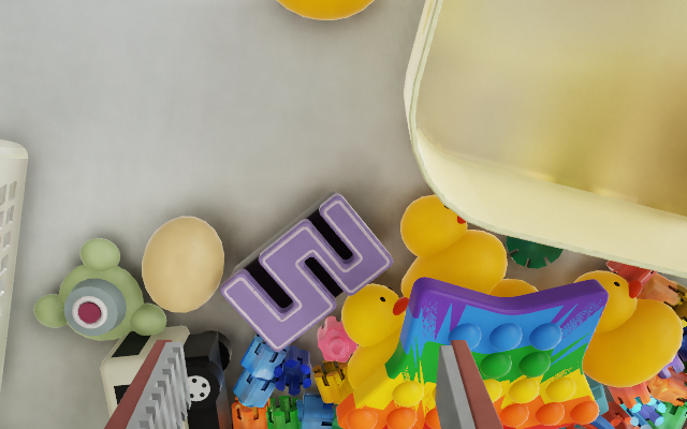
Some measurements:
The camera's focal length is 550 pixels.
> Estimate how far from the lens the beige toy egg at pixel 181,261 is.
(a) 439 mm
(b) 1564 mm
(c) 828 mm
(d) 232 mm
(d)
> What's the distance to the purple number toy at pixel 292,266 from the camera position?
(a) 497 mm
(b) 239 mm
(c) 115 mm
(b)
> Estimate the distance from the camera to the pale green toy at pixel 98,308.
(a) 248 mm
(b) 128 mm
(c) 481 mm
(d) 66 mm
(a)
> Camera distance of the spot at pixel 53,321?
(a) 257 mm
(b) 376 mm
(a)
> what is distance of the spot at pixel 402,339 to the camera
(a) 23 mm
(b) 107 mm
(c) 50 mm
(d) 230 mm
(d)
